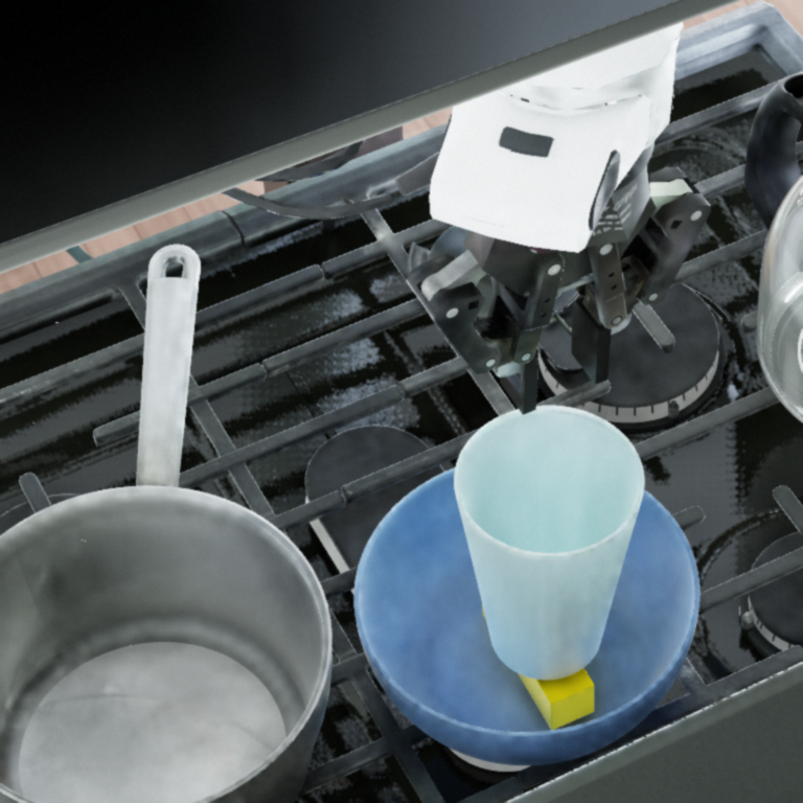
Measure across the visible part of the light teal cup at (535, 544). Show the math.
Real size ≈ 8.3 cm
Opposite edges: (471, 560), (635, 520)
Size in the image = √((635 − 471)² + (560 − 520)²) = 169 px
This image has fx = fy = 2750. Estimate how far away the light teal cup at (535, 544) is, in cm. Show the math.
Distance from the camera = focal length × real size / size in the image = 2750 × 8.3 / 169 = 135.1 cm
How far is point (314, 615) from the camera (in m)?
1.348
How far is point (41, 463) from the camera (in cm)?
157.5
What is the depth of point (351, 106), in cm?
58.7
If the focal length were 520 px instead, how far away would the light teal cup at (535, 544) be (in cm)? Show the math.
Distance from the camera = focal length × real size / size in the image = 520 × 8.3 / 169 = 25.5 cm
